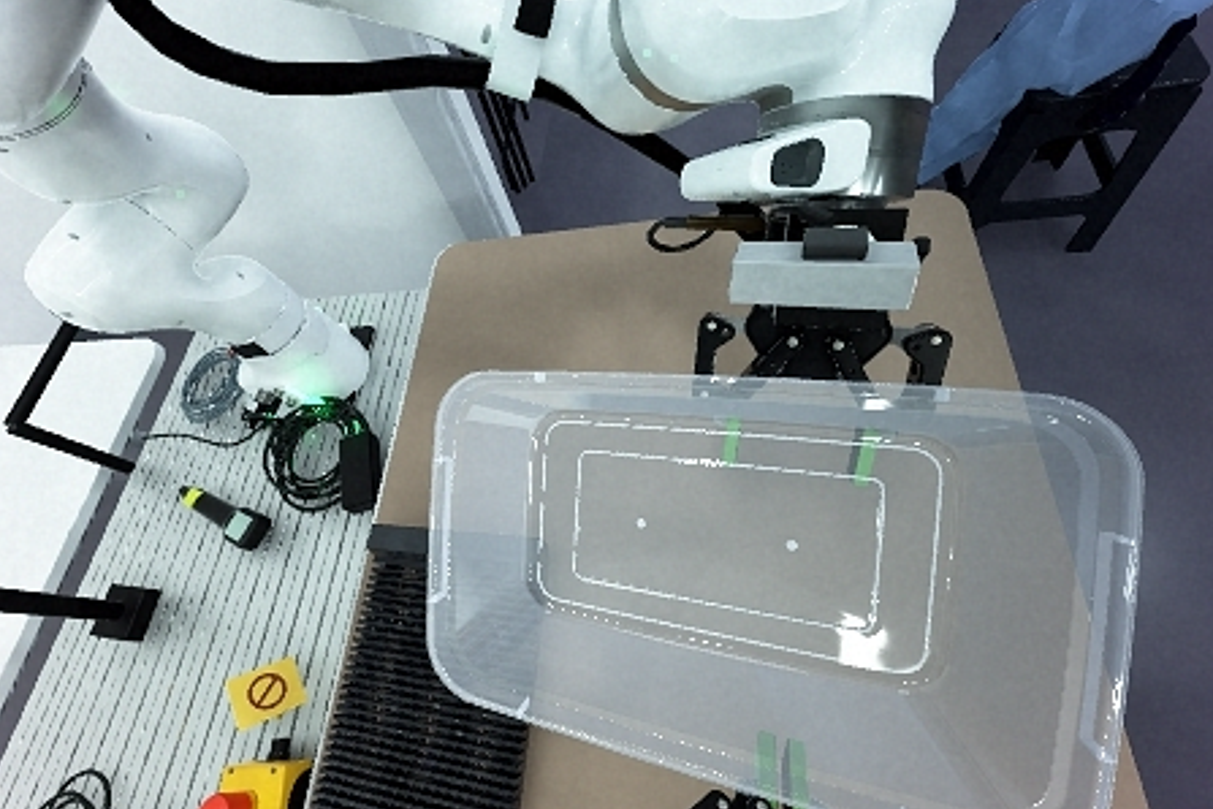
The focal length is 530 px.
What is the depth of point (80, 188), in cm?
44.5
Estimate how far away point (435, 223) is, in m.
1.605
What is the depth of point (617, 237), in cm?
65.8
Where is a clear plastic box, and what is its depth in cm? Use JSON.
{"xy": [807, 528], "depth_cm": 34.7}
